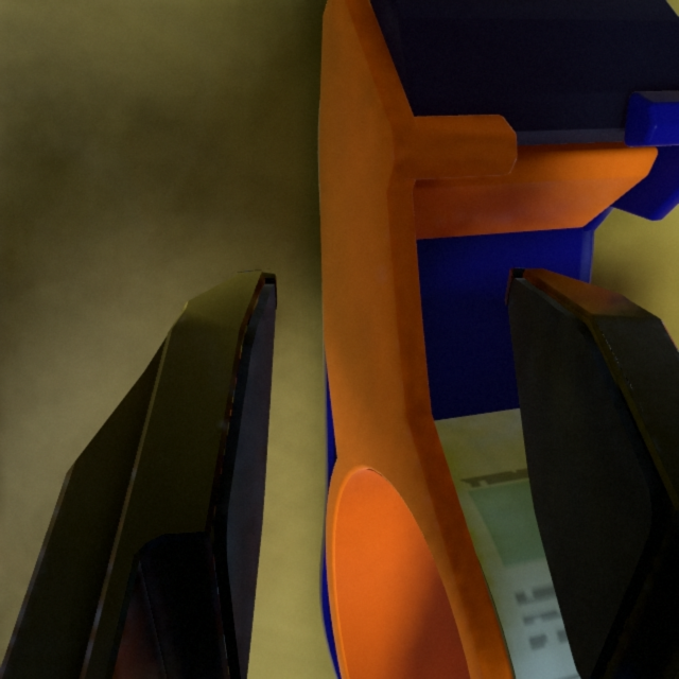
Straight-line distance, gripper fingertips to the spot at (372, 560)?
Options: 7.7 centimeters | 15.7 centimeters
7.7 centimeters
Straight-line distance, gripper fingertips to the spot at (331, 552)?
Options: 4.3 centimeters | 7.4 centimeters
7.4 centimeters
Straight-line distance, gripper fingertips to the spot at (419, 191)?
2.4 centimeters.
